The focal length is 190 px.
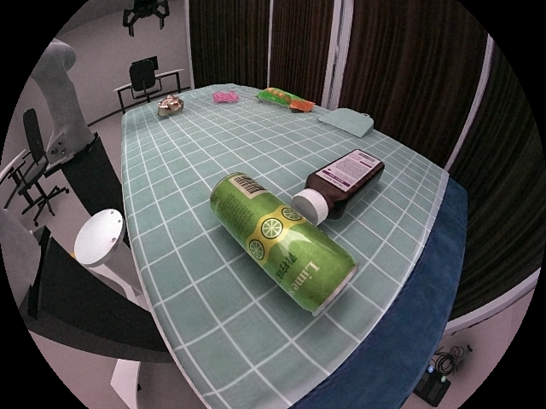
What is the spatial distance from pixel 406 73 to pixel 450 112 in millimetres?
206

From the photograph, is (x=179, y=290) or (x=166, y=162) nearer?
(x=179, y=290)

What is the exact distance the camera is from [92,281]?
247 millimetres

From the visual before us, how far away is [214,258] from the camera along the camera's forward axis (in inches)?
7.00

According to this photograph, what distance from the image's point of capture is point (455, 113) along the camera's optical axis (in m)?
0.376

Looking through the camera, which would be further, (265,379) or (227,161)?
(227,161)

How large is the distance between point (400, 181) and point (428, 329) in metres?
0.249

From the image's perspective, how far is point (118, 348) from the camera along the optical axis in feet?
0.787

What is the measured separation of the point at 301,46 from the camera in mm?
603

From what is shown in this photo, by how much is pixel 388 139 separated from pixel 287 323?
0.497 meters

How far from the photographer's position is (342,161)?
23.9 centimetres

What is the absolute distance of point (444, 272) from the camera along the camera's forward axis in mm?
159

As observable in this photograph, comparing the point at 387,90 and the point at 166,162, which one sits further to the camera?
the point at 387,90

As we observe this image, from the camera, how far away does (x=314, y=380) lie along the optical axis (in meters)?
0.099

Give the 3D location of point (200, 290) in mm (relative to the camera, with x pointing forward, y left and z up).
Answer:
(153, 66, -78)

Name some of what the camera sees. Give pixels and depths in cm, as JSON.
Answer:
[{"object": "dark blue cloth", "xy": [391, 360], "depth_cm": 10.3}, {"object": "light green dustpan", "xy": [345, 121], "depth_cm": 44.1}, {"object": "green drink can", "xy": [298, 250], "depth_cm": 12.5}, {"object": "gold foil bag", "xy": [174, 106], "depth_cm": 49.3}, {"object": "brown bottle", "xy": [345, 185], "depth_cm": 20.2}]

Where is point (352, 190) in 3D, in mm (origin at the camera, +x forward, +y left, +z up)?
(198, -89, 16)

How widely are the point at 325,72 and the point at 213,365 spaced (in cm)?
81.9
